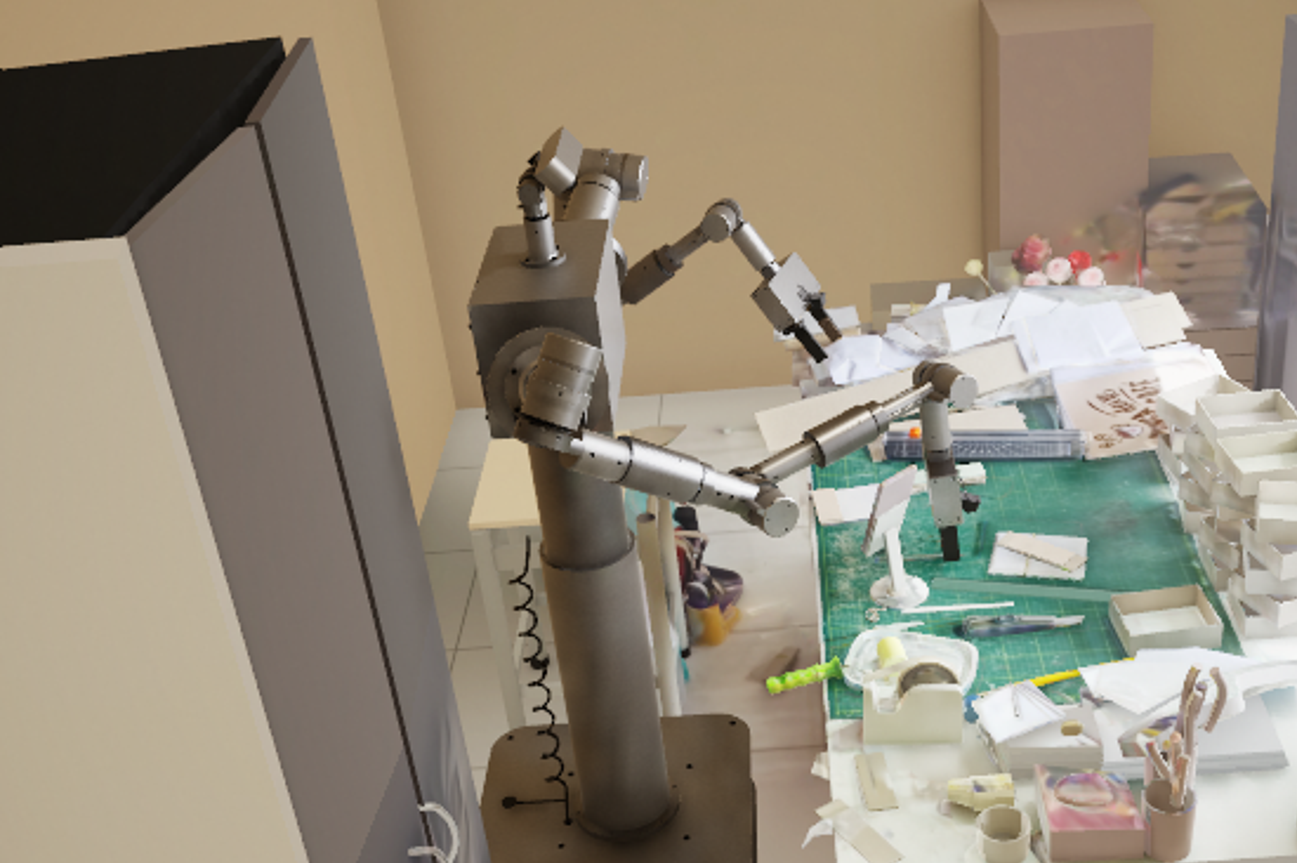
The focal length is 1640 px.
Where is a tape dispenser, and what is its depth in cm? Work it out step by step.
Position in the image: (925, 682)
Endpoints: (863, 700), (961, 700)
Span in pixels = 961 - 863 = 98 px
Actual span ≈ 13.1 cm
Distance = focal length * actual span / span in pixels = 1640 * 13.1 / 98 = 219.2 cm
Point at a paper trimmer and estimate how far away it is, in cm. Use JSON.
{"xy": [993, 444], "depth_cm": 287.7}
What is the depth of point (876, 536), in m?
2.476
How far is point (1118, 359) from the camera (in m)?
2.997
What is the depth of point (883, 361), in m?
3.076
